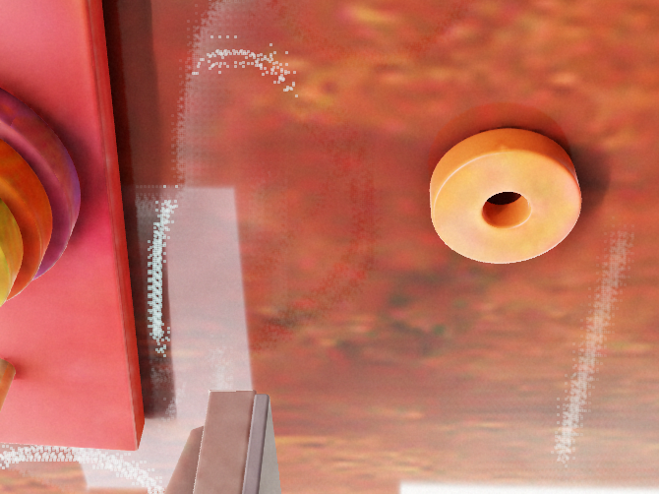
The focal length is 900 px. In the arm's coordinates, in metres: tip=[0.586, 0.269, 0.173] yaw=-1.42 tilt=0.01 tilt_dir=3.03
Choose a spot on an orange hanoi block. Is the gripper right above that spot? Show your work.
Orange hanoi block: pixel (479, 231)
Where the gripper would land: (440, 51)
Offset right in the image ≈ 0.010 m
Offset up in the image ≈ -0.037 m
Image right, in the arm's axes = (cos(yaw), sin(yaw)) = (cos(-1.42), sin(-1.42)) = (0.150, -0.989)
Image up, in the arm's axes = (-sin(yaw), cos(yaw)) = (0.989, 0.150)
Move = offset right × image right + offset up × image up = 0.010 × (0.150, -0.989) + (-0.037) × (0.989, 0.150) = (-0.035, -0.015) m
Target = tip + move = (0.586, 0.269) + (-0.035, -0.015) = (0.551, 0.254) m
Distance to move = √((-0.035)² + (-0.015)²) = 0.038 m
Lined up (within 0.02 m)? 0.038 ≥ 0.02, so no
